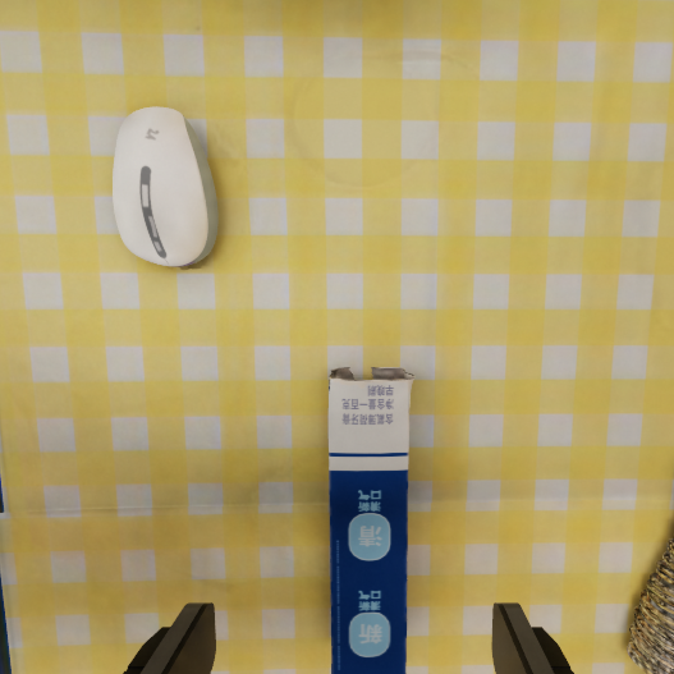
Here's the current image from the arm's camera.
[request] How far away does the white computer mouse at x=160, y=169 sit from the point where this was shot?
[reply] 21.8 centimeters
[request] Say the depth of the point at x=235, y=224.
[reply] 24.9 centimeters
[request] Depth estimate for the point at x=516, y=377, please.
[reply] 23.3 centimeters
